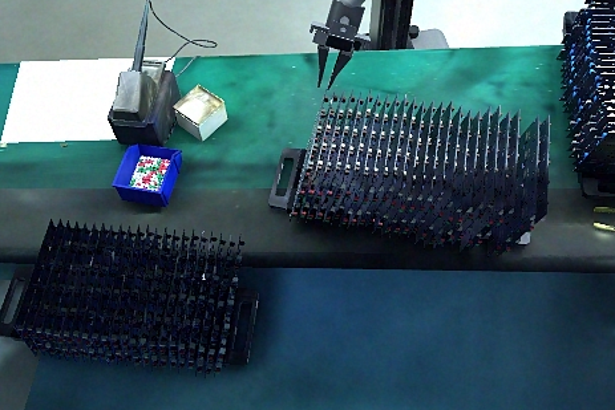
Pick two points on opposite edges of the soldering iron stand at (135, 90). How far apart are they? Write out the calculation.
Actual span ~ 8.2 cm
Opposite edges: (117, 84), (155, 97)
Apparent span = sqrt((155 - 117)**2 + (97 - 84)**2) = 40 px
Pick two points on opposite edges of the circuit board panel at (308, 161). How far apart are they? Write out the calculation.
Actual span ~ 23.3 cm
Opposite edges: (294, 217), (326, 96)
Apparent span = sqrt((326 - 294)**2 + (217 - 96)**2) = 125 px
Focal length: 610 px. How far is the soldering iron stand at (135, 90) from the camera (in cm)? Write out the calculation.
Depth = focal length * actual span / apparent span = 610 * 8.2 / 40 = 125.0 cm
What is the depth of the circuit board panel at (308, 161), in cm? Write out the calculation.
Depth = focal length * actual span / apparent span = 610 * 23.3 / 125 = 113.7 cm
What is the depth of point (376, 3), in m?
1.860
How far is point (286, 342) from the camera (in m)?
1.098
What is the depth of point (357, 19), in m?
1.016
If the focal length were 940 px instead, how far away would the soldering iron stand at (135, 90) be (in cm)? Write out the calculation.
Depth = focal length * actual span / apparent span = 940 * 8.2 / 40 = 192.7 cm
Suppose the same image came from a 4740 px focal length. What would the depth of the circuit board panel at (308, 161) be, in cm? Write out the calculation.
Depth = focal length * actual span / apparent span = 4740 * 23.3 / 125 = 883.5 cm
